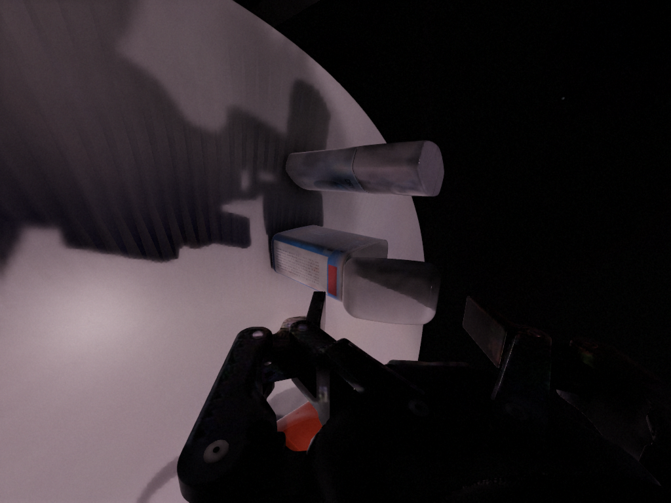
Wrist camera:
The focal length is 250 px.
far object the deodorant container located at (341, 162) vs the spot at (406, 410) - the deodorant container located at (341, 162)
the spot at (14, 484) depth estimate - 12.8 cm
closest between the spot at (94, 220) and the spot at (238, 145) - the spot at (94, 220)
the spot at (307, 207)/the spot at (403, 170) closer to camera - the spot at (403, 170)
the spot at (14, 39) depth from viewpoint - 10.4 cm
